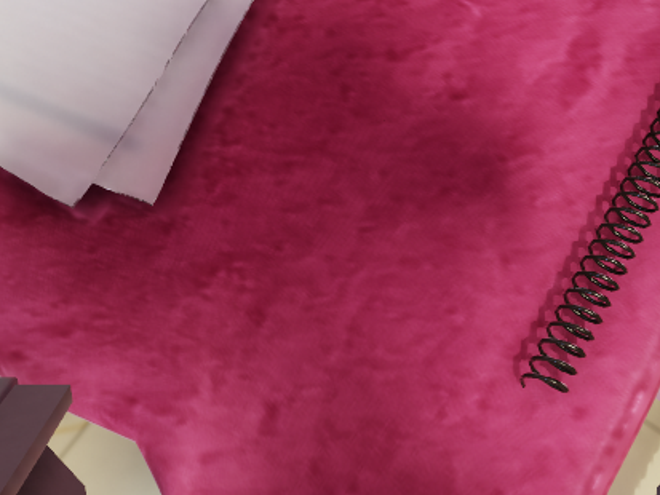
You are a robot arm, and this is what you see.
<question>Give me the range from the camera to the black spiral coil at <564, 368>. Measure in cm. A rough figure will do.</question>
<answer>Its depth is about 26 cm.</answer>
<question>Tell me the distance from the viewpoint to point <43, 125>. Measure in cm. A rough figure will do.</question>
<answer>The camera is 31 cm from point <43, 125>.</answer>
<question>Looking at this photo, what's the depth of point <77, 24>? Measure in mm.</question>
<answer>Somewhere near 317 mm.</answer>
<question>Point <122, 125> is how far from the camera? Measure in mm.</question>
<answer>Point <122, 125> sits about 304 mm away.</answer>
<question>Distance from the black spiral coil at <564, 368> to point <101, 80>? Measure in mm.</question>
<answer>Estimated: 176 mm.</answer>
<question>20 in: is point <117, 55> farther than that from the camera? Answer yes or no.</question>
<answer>No</answer>
